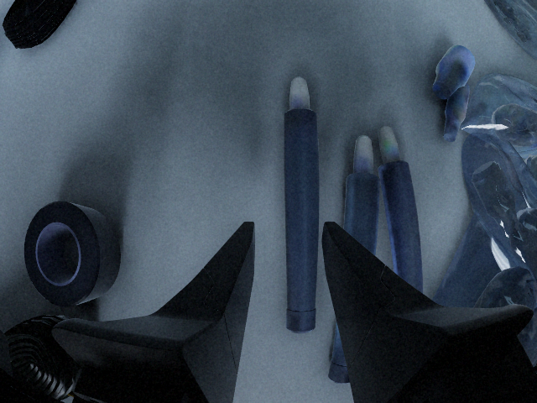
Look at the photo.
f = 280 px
1. Can you tell me the distance from the gripper's fingers to the clear bag seen at (512, 24)? Use inches.
13.3
2. From the wrist cam's point of view, where is point (319, 102) relative to the gripper's aim, horizontally and vertically? Use inches.
right: 0.8, up: 1.6
3. Give me the in-plane correction for aiming the gripper at point (360, 110). Use inches.
right: 1.7, up: 1.5
4. Distance and direction, both horizontal and vertical, from the gripper's aim to point (422, 71)? Use inches.
right: 3.8, up: 2.5
5. State the distance between the gripper fingertips and the dark blue pen seen at (301, 232). Use inches.
0.3
